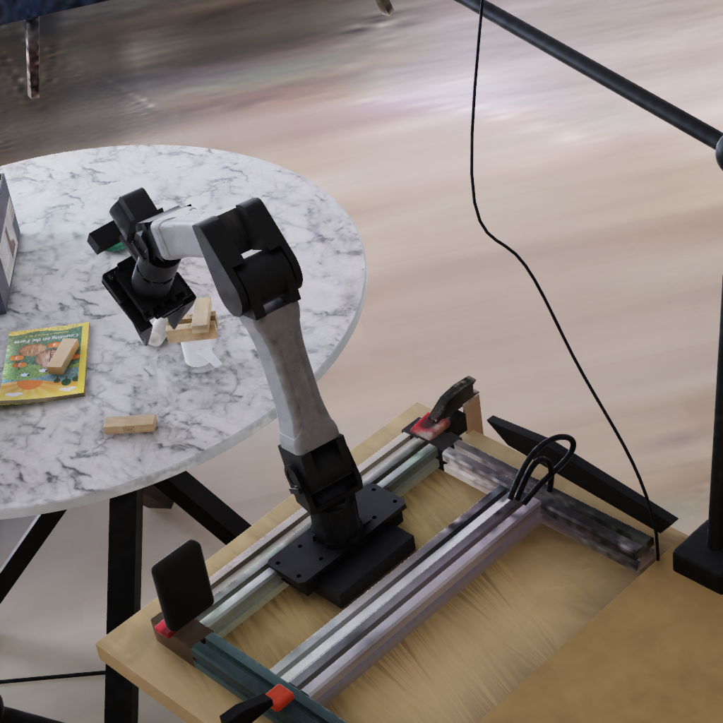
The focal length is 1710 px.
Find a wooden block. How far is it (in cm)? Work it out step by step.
Pixel: (113, 423)
Edge pixels: (103, 425), (157, 422)
Size in pixels = sqrt((157 - 103)**2 + (425 - 422)**2) = 54 px
True size ~ 7.8 cm
Distance = focal length * true size / size in pixels = 1710 * 7.8 / 54 = 247.0 cm
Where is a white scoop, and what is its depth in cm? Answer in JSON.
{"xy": [204, 349], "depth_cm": 260.9}
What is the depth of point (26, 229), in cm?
303.7
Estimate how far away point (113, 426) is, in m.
2.514
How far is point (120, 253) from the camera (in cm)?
293.3
